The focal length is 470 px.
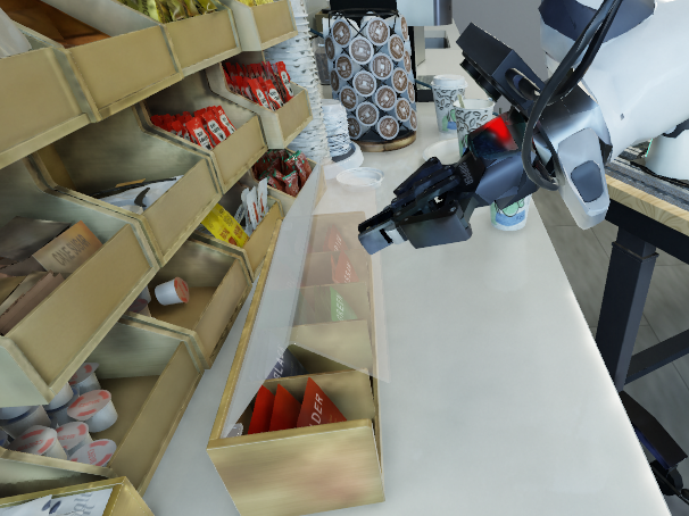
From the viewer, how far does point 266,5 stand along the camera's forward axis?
74.6 cm

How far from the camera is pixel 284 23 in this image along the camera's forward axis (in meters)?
0.803

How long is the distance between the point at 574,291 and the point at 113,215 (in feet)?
6.342

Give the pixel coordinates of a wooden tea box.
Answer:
[324,329]

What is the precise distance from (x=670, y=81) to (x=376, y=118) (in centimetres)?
79.7

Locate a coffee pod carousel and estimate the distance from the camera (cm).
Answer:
(391, 122), 110.4 cm

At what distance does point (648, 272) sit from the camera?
3.222ft

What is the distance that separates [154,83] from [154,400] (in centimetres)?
29.1

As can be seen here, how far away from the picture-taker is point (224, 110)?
2.500 ft

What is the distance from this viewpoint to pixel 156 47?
0.531 metres

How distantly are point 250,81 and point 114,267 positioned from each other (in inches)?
15.70

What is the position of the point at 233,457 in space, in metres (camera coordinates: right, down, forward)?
(-0.066, 0.141, 0.338)

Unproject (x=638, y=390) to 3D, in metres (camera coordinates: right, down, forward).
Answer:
(1.040, 0.467, 1.382)

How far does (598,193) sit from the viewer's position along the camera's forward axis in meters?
0.343

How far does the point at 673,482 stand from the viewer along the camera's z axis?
1.000 meters

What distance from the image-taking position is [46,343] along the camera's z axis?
36.1 centimetres
